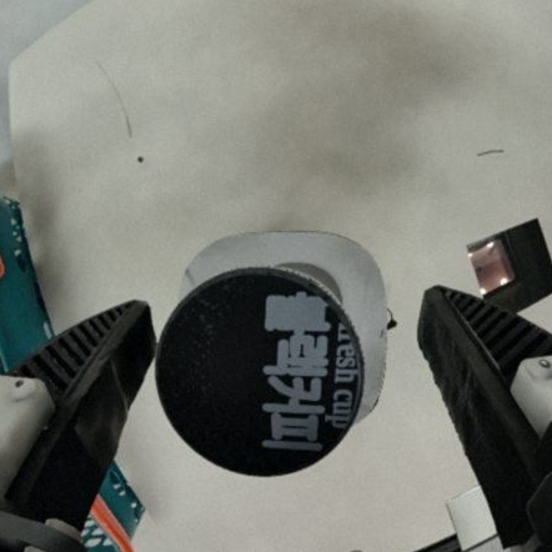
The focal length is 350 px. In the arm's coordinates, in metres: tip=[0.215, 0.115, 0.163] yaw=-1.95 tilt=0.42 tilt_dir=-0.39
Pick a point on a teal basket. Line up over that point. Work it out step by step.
Teal basket: at (9, 306)
Where the gripper would land: (297, 302)
Gap right in the picture ~ -0.205 m
Gap up in the picture ~ 0.004 m
Picture right, in the arm's axes = (cos(yaw), sin(yaw)) = (cos(-1.95), sin(-1.95)) = (-0.370, -0.929)
Picture up, in the arm's axes = (-sin(yaw), cos(yaw)) = (0.929, -0.370)
Move = gap right * picture right + gap up * picture up = -0.205 * (-0.370, -0.929) + 0.004 * (0.929, -0.370) = (0.080, 0.189) m
Target = tip + move = (0.215, 0.115) + (0.080, 0.189) = (0.295, 0.304) m
Length of the move = sqrt(0.080**2 + 0.189**2) = 0.205 m
Lined up before the move (within 0.02 m)? 0.205 >= 0.02, so no
